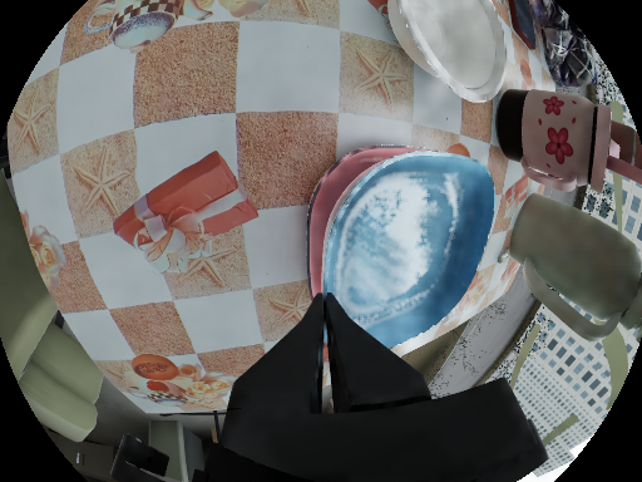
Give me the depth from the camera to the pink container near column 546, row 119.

127 millimeters

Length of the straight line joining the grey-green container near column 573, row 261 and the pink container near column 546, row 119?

230 millimeters

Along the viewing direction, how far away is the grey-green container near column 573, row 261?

196 millimeters

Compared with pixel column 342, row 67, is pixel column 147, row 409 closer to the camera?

no

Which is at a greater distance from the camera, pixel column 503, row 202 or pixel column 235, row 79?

pixel column 503, row 202

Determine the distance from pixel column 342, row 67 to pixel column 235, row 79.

72 millimeters

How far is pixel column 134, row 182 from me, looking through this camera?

111 millimeters

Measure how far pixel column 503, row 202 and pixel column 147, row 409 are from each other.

589 millimeters

